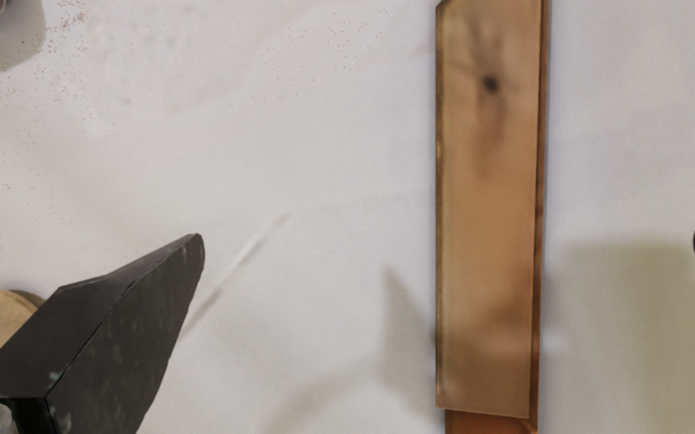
Which one's further back, the spot at (543, 170) or the spot at (466, 424)?
spot at (466, 424)

Which of these two is further from the camera: the light brown wood offcut at (477, 210), the spot at (125, 296)?
light brown wood offcut at (477, 210)

Order the spot at (335, 54) and the spot at (94, 244) by distance to the camera: which is closest?
spot at (335, 54)

